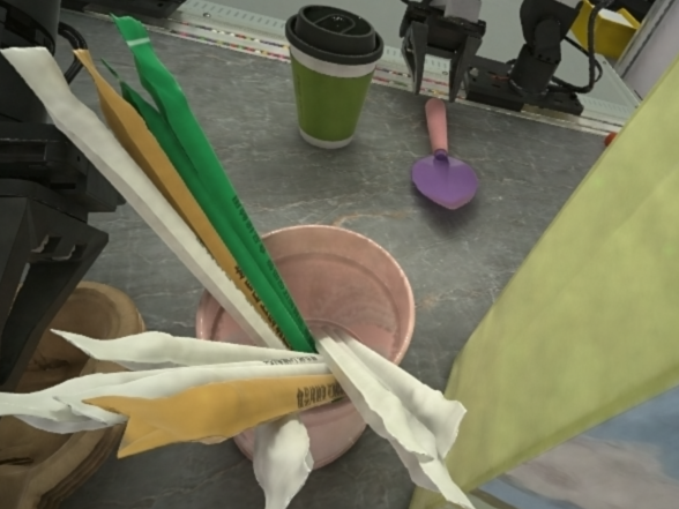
The range offset of the paper-wrapped straws located at (149, 201) beyond the white wrapped straws located at (437, 476) is 3.1 inches.
Between the black cup lid located at (326, 36) and the white wrapped straws located at (437, 476), the distance is 13.4 inches.
The paper-wrapped straws located at (149, 201) and the spot at (489, 419) are 6.1 inches apart.
By my estimate, the black cup lid located at (326, 36) is 12.9 inches from the camera.
